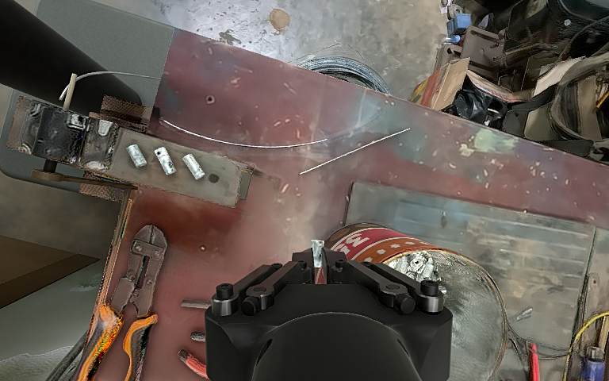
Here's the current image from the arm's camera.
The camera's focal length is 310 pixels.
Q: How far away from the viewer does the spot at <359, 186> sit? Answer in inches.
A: 15.9 in
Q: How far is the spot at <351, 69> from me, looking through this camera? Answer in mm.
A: 1249 mm
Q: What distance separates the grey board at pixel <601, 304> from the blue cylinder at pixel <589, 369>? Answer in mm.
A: 98 mm
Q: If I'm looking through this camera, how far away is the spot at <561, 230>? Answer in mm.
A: 454 mm
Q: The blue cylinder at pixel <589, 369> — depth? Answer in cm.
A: 45.1 cm
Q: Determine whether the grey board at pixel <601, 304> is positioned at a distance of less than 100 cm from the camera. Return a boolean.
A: True
